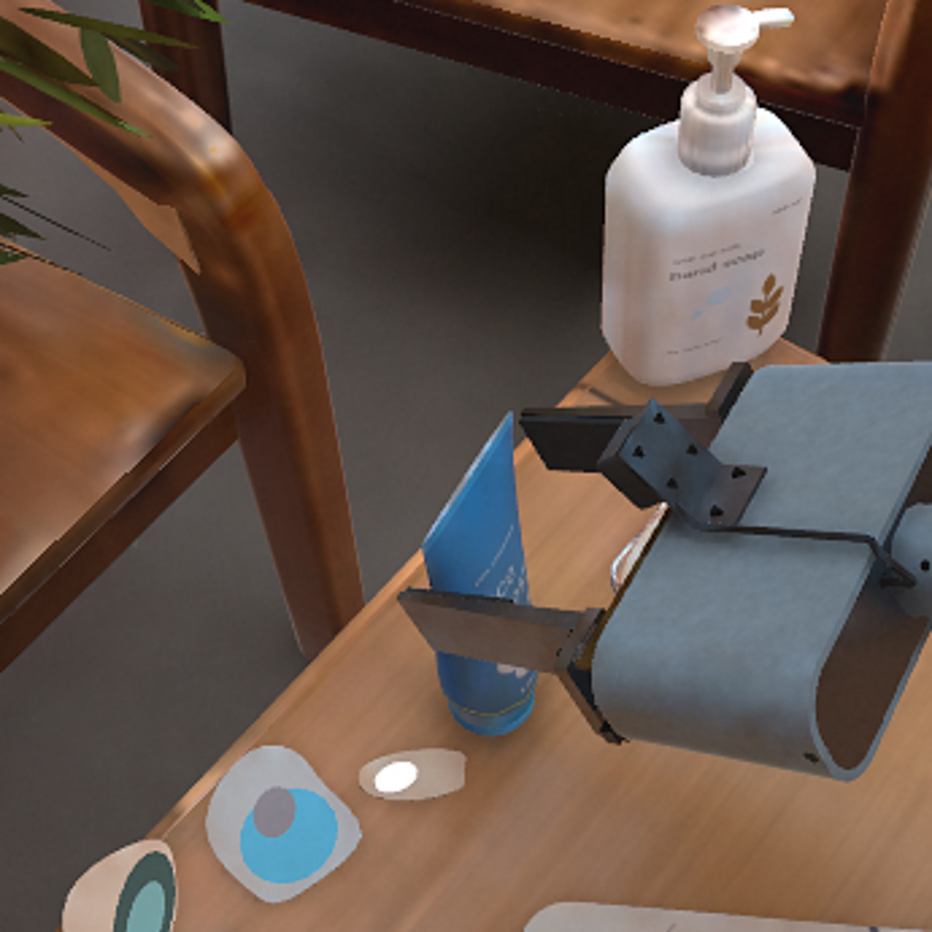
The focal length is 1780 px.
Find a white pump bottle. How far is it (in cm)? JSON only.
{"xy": [668, 263], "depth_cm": 80.4}
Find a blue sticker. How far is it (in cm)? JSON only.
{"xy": [298, 822], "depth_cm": 74.3}
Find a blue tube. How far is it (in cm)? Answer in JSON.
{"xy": [466, 533], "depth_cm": 66.4}
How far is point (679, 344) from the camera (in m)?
0.85
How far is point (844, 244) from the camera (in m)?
1.33
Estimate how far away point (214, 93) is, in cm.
153.9
